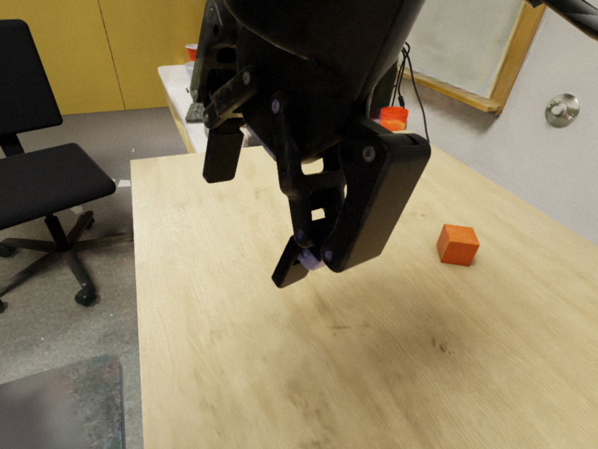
<question>So how far away from us is the office chair at (35, 175) in this picture? Round it. Don't use digits.</question>
<answer>fifty-three inches</answer>
<question>Pick the nearer of the spot at (368, 362) and the spot at (304, 80).</question>
<answer>the spot at (304, 80)</answer>
<question>Which is nearer to the camera, would you say: the spot at (350, 90) or the spot at (180, 173)?</question>
<answer>the spot at (350, 90)</answer>
<question>The office chair at (35, 175) from the spot at (496, 349), distance? Round it. Don't use digits.</question>
<answer>sixty-four inches</answer>
<question>Give the 3D distance separating the spot at (345, 241) and the spot at (350, 90). Round it. Don't use digits.</question>
<answer>two inches</answer>
